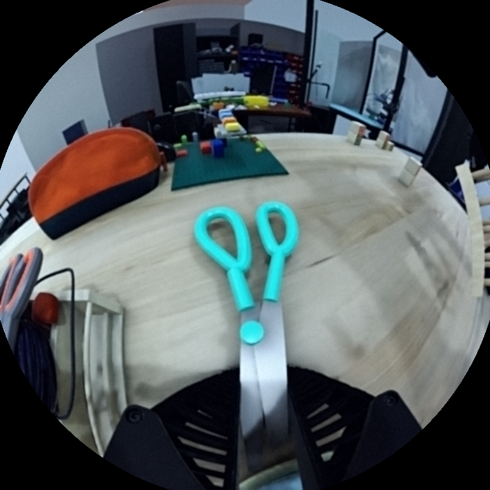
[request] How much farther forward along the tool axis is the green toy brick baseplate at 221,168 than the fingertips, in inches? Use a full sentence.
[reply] Projected onto the approach axis, the distance from the fingertips to the green toy brick baseplate at 221,168 comes to 7.1 inches.
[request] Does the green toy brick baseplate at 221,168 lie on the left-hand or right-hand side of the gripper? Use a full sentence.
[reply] In this image, the green toy brick baseplate at 221,168 sits on the gripper's left.
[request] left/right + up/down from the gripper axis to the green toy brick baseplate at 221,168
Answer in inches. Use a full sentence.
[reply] Aligning the claw with the green toy brick baseplate at 221,168 in the gripper frame takes 1.7 inches to the left and 5.6 inches up.
